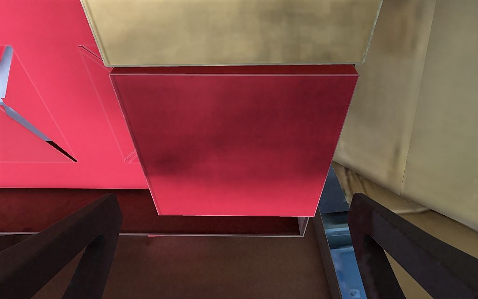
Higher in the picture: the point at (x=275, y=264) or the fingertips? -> The fingertips
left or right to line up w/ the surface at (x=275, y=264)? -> Right
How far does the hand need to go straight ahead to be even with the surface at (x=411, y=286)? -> Approx. 8.0 cm
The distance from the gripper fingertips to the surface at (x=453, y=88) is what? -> Approx. 23.6 cm
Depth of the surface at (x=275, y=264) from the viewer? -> Approx. 36.1 cm
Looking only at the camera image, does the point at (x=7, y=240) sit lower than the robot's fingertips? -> Yes
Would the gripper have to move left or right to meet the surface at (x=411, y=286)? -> Right
